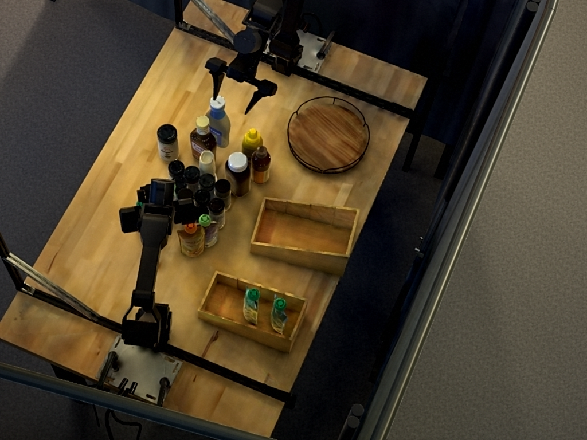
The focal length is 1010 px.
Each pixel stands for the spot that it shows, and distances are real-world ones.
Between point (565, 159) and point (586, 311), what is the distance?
2.032 ft

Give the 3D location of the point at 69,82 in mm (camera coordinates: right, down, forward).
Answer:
(-862, -529, 3893)

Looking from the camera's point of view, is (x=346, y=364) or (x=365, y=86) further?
(x=346, y=364)

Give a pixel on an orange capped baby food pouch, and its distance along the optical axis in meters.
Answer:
(193,244), 2.679 meters

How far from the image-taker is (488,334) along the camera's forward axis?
140.24 inches

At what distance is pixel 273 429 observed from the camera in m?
2.565

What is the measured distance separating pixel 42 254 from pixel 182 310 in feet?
1.354

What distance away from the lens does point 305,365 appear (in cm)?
347.1

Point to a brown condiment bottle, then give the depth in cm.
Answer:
(257,165), 275.3 cm

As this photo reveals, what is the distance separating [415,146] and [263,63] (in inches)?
33.54

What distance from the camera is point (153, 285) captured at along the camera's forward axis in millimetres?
2273

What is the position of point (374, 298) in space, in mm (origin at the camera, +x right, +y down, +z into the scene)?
(287, 279, 3592)

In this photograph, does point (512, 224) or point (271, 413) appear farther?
point (512, 224)

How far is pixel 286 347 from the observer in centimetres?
261.1

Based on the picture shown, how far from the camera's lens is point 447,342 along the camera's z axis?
353.9 cm

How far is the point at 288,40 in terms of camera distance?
2853 mm

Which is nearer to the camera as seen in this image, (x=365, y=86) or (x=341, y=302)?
(x=365, y=86)

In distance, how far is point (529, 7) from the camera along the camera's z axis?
180.7 centimetres

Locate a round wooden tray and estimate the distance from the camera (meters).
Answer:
[335, 151], 2.887 meters

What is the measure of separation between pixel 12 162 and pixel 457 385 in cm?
179.4
